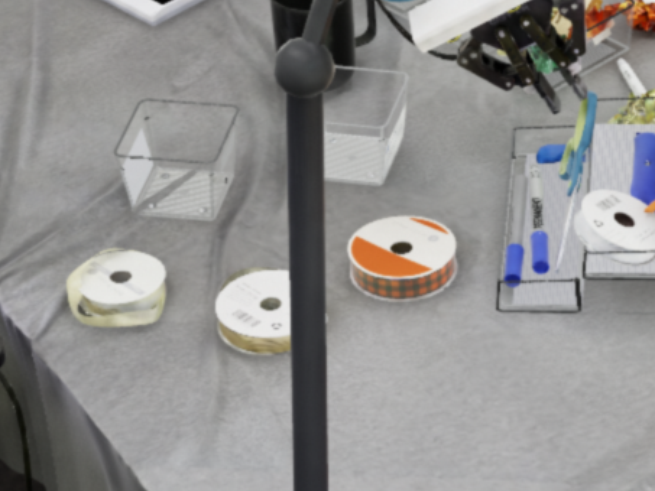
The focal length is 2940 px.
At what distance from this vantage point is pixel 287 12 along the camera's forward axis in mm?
2903

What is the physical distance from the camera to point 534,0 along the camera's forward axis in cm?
267.8

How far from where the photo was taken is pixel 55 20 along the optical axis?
122.57 inches

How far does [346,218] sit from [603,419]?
1.278 feet

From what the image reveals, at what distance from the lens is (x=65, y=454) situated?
2.69 m

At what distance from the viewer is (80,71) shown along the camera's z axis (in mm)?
3029

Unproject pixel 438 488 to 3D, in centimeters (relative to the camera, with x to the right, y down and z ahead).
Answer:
(9.3, 20.4, 245.3)

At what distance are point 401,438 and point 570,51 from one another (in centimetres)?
42.6

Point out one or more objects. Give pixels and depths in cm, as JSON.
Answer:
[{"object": "clear bin", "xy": [164, 162], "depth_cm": 274.9}, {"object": "white ribbon spool", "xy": [142, 276], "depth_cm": 269.3}]

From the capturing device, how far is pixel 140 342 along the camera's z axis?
2.65 metres

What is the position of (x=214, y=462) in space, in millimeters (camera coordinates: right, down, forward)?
(-96, 185, 2501)

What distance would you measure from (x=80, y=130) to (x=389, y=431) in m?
0.58

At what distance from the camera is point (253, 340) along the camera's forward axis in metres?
2.61

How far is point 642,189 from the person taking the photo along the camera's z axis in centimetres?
269.3
